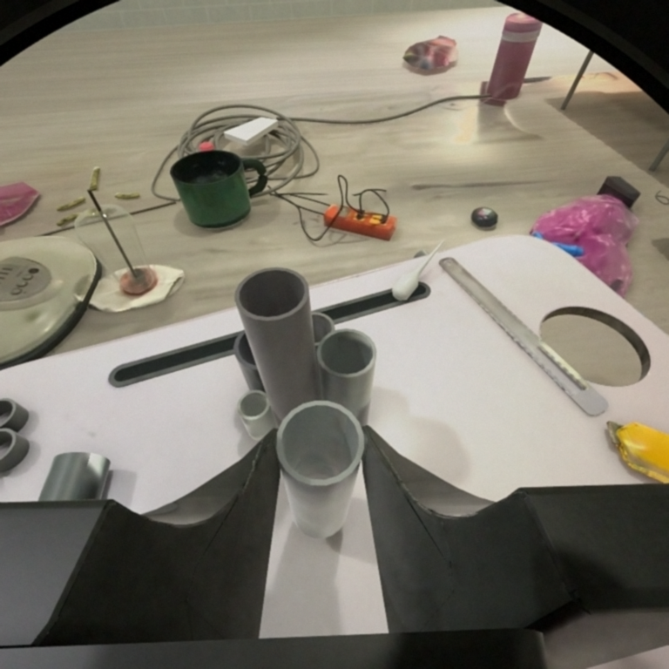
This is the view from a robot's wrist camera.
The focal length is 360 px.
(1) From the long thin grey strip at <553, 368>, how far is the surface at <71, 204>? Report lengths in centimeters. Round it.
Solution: 110 cm.
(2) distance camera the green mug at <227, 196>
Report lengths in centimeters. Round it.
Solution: 79 cm.
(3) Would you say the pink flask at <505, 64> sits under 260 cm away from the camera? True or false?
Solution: True.
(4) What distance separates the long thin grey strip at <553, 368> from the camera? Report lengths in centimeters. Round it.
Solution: 29 cm.
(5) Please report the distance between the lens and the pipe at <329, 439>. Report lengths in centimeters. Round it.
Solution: 17 cm.
